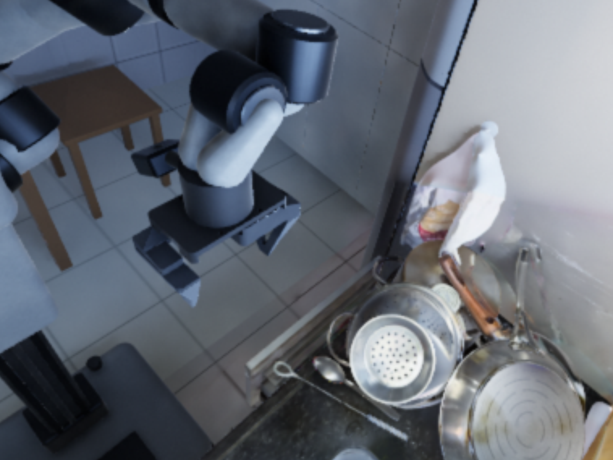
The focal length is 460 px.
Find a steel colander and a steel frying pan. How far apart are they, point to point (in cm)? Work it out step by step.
Steel colander: at (393, 339), depth ≈ 74.7 cm
Steel frying pan: at (508, 438), depth ≈ 74.3 cm
Gap in the image plane ≈ 24.3 cm
Depth gap = 74.7 - 74.3 = 0.4 cm
Straight-line distance = √(gap in the image plane² + depth gap²) = √(24.3² + 0.4²) = 24.3 cm
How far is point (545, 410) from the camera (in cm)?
76.9
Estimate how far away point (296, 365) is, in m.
1.059
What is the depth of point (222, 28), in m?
0.389
